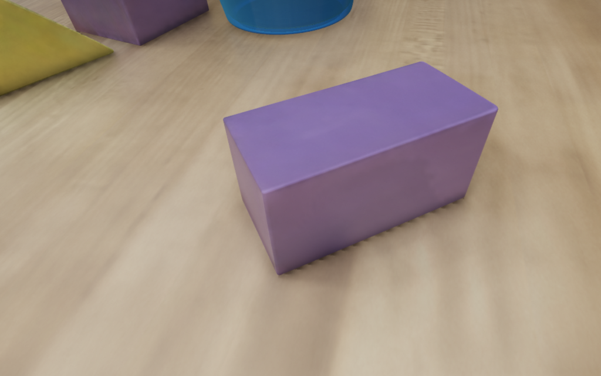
The camera is separated from the purple block @ column 356, row 148 by 0.10 m.
In this image, the depth of pixel column 131, row 98 is roughly 0.20 m.
Taking depth into account, pixel column 220, row 341 and the purple block @ column 356, row 148 are 0.07 m apart.
In this image, the depth of pixel column 299, row 352 is roughly 0.10 m.
The distance between the lens and pixel column 73, row 267 is 0.12 m.
